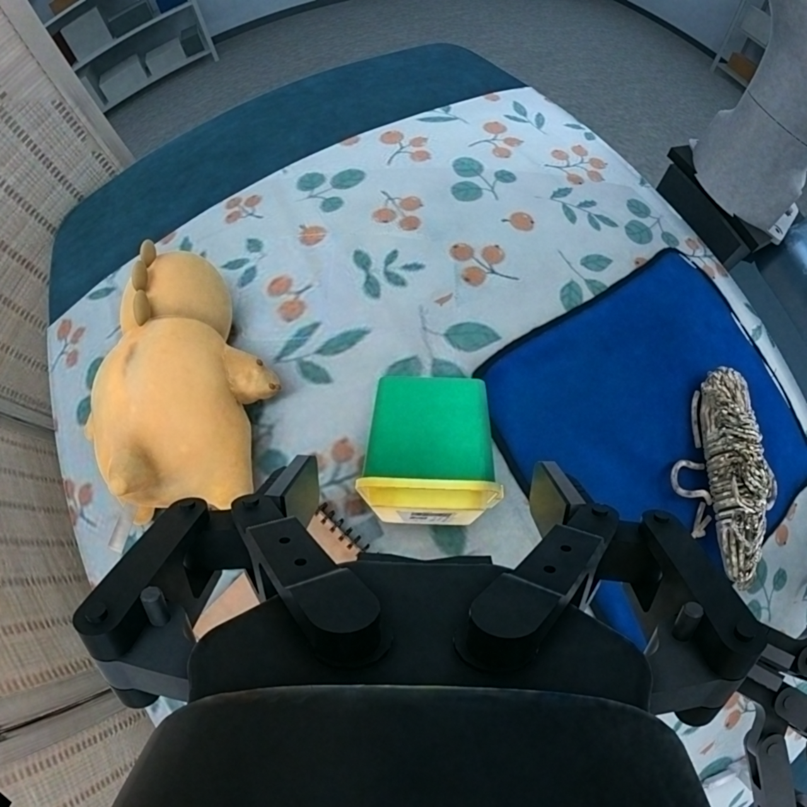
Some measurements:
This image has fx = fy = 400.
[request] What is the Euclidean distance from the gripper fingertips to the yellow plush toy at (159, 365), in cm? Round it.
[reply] 17 cm
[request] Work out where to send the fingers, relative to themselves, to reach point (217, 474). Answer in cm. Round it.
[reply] Left: 13 cm; down: 4 cm; forward: 7 cm
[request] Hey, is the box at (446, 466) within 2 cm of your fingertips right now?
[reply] No
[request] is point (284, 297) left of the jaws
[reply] Yes
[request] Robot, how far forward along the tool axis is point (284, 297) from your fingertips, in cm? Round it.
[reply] 19 cm
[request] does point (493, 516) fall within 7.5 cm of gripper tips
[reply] No
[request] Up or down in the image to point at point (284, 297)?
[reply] Up
